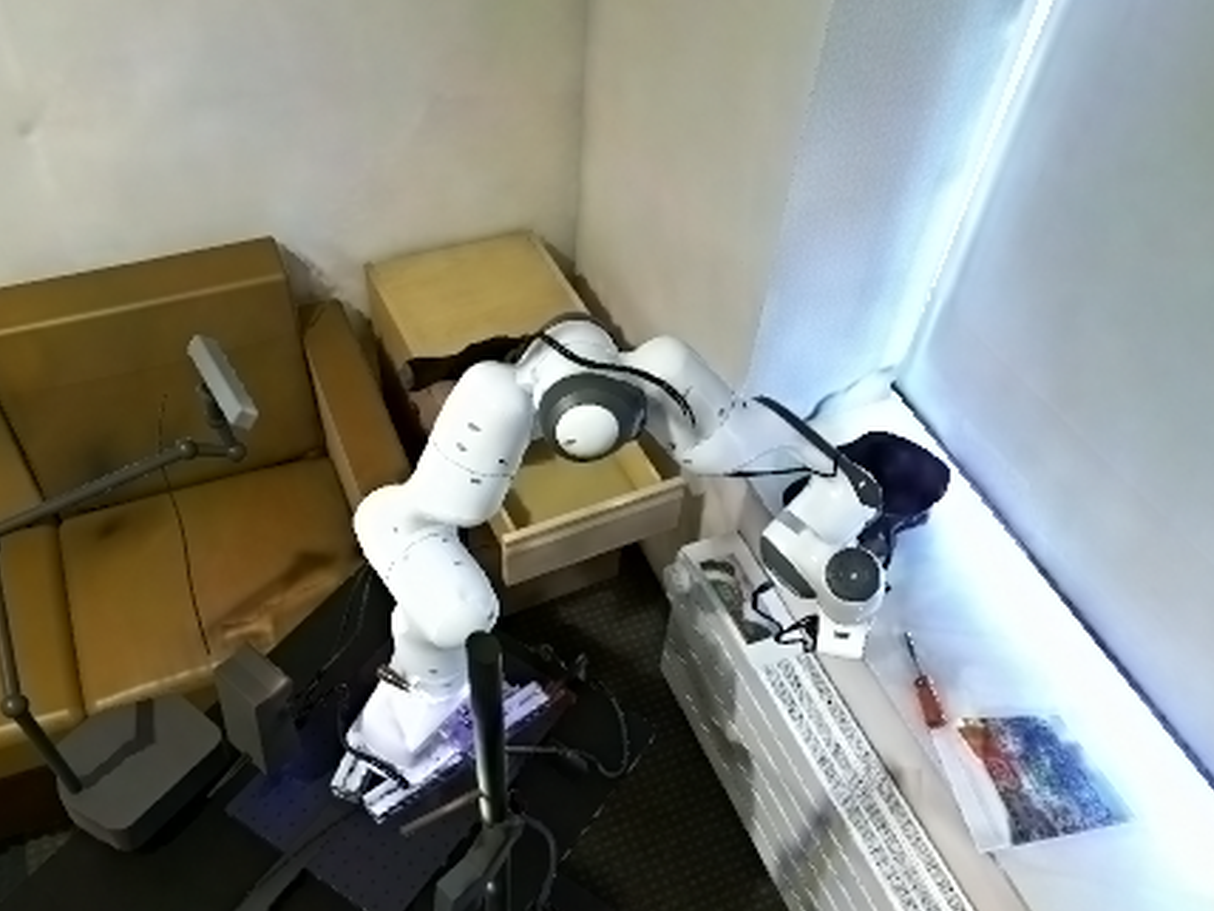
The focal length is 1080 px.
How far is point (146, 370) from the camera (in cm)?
215.0
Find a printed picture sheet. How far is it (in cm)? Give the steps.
Pixel: (1036, 798)
Endpoints: (1019, 715), (1045, 839)
Size in the image = √((1045 − 1019)² + (839 − 715)²) = 127 px
True size ≈ 20.8 cm
Distance = focal length × true size ÷ size in the image = 1080 × 20.8 ÷ 127 = 176.9 cm
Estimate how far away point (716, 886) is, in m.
2.355
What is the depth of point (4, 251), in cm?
202.1
